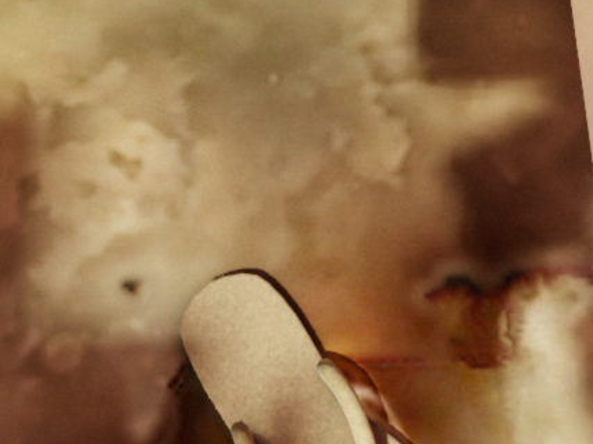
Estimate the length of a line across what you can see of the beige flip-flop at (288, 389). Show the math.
Real size ≈ 7.9 cm
Opposite edges: (233, 437), (327, 358)
Apparent size = √((327 - 233)² + (437 - 358)²) = 123 px
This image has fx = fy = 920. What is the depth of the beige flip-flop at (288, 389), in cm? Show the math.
Depth = focal length × real size / apparent size = 920 × 7.9 / 123 = 59.1 cm
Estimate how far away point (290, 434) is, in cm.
60.2
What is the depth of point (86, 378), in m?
0.638
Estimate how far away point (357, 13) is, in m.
0.733
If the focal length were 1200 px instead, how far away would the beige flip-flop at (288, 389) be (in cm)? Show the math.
Depth = focal length × real size / apparent size = 1200 × 7.9 / 123 = 77.1 cm
